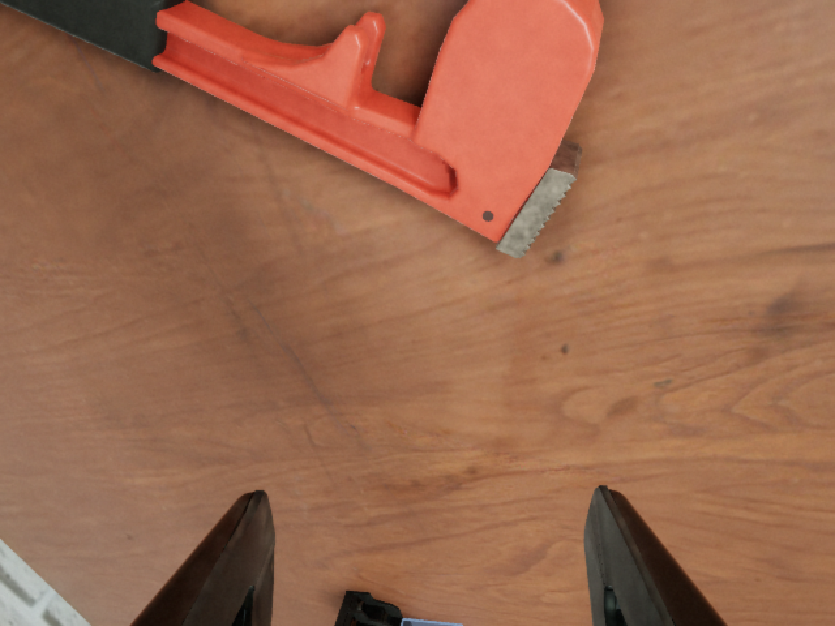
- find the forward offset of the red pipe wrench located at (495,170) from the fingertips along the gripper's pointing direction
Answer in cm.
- 8.7 centimeters
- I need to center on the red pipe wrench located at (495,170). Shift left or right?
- right
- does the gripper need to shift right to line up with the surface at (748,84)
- yes
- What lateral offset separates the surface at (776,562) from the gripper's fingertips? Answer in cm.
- right 13.8 centimeters
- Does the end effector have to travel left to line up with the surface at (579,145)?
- no
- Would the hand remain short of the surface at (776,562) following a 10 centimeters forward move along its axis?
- no
